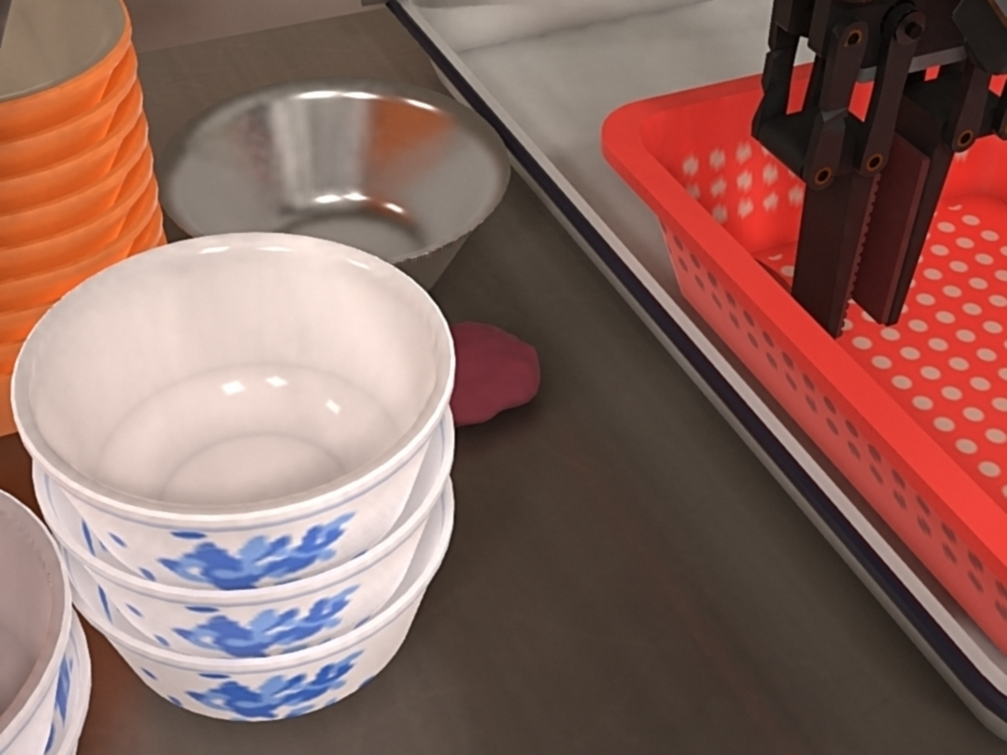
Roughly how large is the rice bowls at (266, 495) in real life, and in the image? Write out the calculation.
Real span ≈ 13.6 cm
Edges: (193, 238), (326, 705)
Span in the image = √((326 - 193)² + (705 - 238)²) = 486 px
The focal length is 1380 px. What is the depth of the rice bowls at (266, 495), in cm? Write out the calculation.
Distance from the camera = focal length × real span / span in the image = 1380 × 13.6 / 486 = 38.6 cm
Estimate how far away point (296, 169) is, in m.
0.594
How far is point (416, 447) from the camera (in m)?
0.334
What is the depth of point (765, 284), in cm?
45.5
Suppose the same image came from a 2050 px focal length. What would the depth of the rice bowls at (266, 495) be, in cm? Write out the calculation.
Distance from the camera = focal length × real span / span in the image = 2050 × 13.6 / 486 = 57.4 cm
